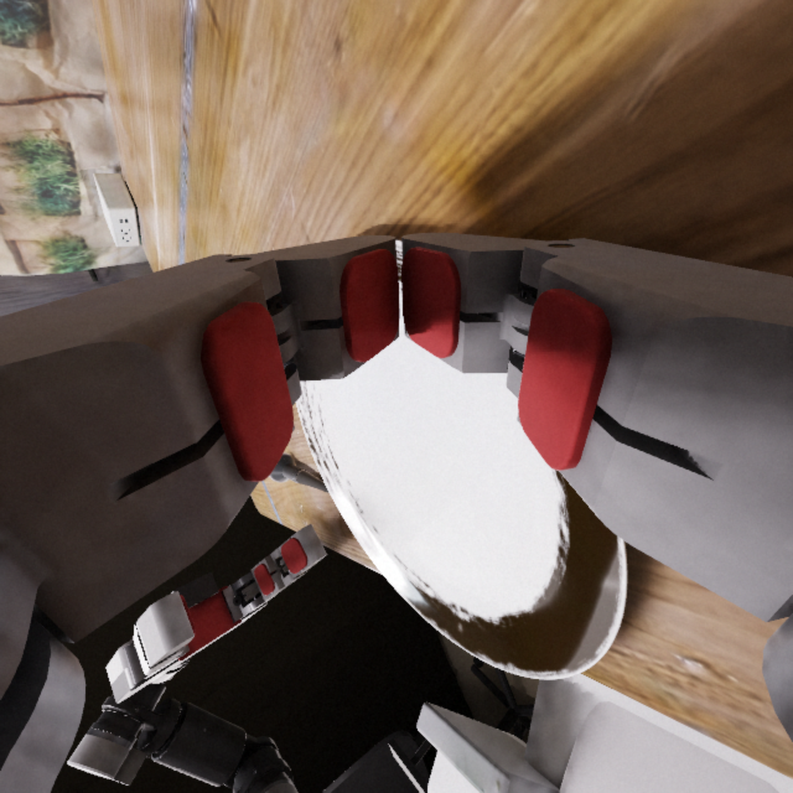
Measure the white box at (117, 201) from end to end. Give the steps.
Actual size ≈ 14.7 cm
Edge pixels: (110, 173), (129, 246)
Size in pixels = √((129 - 110)² + (246 - 173)²) = 75 px
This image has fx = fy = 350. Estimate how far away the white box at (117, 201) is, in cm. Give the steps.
Depth = focal length × actual size / size in pixels = 350 × 14.7 / 75 = 68.6 cm
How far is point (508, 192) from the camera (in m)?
0.122
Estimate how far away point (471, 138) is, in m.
0.126
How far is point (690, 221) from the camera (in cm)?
8.9
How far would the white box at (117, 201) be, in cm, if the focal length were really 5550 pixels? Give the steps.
Depth = focal length × actual size / size in pixels = 5550 × 14.7 / 75 = 1087.8 cm
